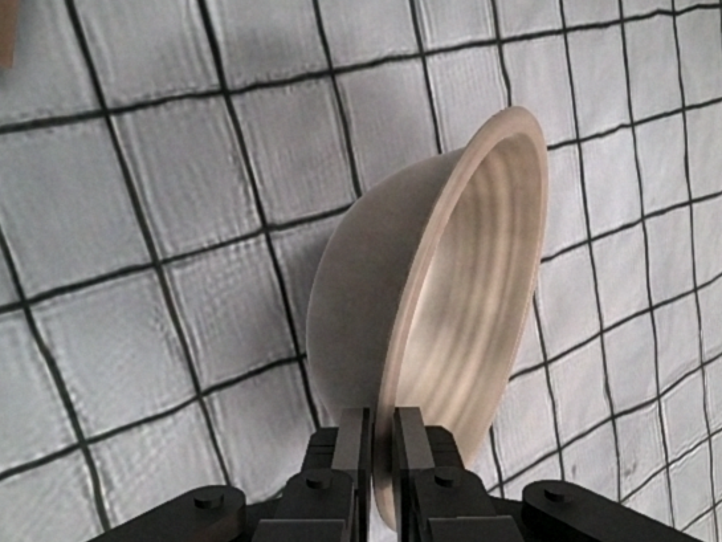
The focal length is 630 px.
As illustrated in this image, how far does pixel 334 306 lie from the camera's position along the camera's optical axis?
0.17 m

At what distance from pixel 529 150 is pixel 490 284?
0.06 meters

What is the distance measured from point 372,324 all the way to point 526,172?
0.311 ft

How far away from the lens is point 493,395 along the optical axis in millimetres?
243

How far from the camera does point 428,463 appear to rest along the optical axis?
11.9 cm

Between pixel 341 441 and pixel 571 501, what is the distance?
0.05 m

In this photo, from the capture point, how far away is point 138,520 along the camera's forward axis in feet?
0.33

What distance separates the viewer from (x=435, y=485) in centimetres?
10.8

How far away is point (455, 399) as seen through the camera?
0.24m

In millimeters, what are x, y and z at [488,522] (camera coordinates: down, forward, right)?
(35, 86, 18)

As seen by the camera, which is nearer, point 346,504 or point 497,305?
point 346,504

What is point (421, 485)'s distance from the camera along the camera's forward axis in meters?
0.11

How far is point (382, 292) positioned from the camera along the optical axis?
152 millimetres

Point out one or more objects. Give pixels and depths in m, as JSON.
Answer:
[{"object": "striped beige bowl", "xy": [420, 333], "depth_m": 0.248}]

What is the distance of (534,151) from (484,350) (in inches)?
3.32

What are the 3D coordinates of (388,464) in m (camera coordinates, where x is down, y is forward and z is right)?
(0.047, 0.151, 0.007)

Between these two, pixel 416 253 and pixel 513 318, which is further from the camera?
pixel 513 318
